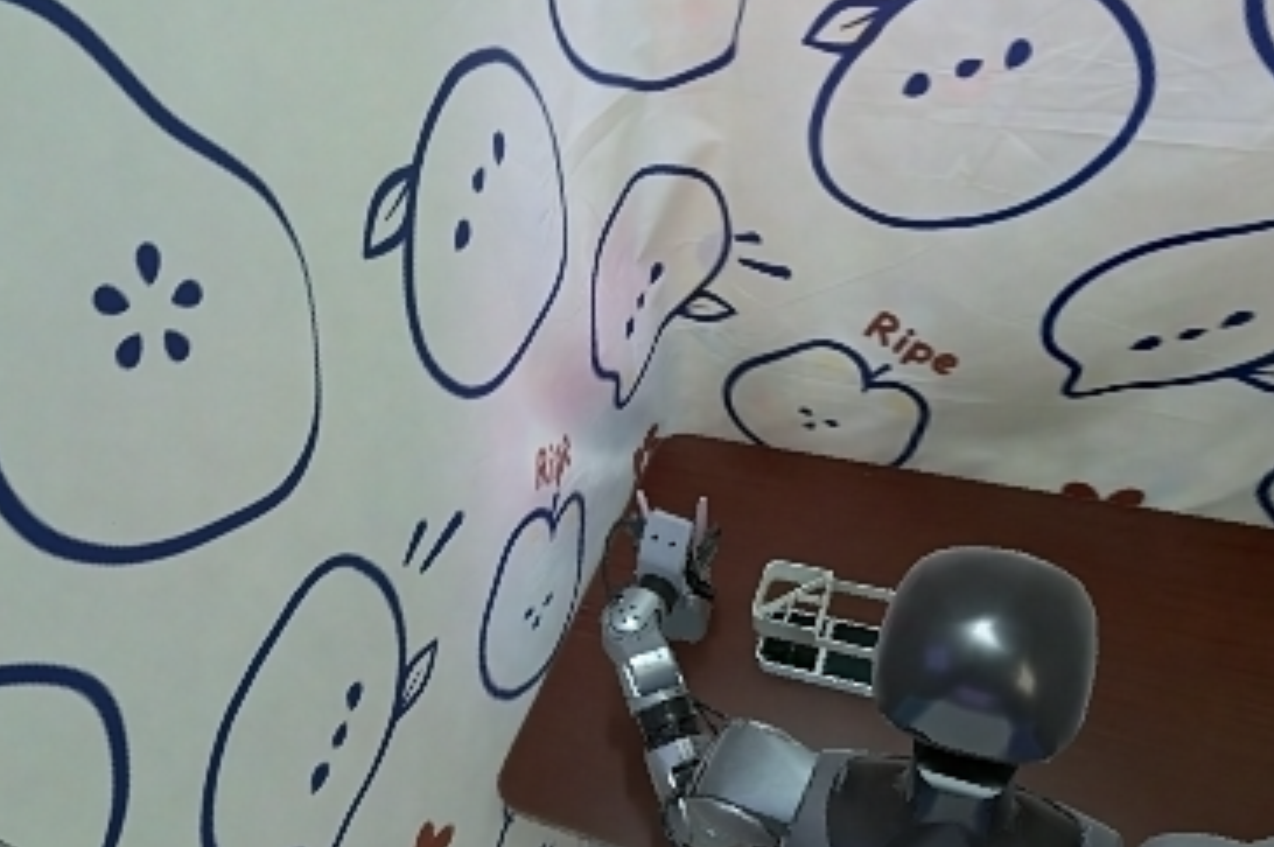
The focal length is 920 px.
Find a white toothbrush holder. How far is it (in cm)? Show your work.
Position in the image: (792, 652)
Endpoints: (804, 678), (830, 570)
Span in the image = √((830 - 804)² + (678 - 570)²) = 111 px
Real span ≈ 13.1 cm
Distance from the camera = focal length × real span / span in the image = 920 × 13.1 / 111 = 108.6 cm
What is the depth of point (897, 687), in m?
0.483
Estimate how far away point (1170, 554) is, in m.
1.071
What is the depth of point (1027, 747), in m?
0.456
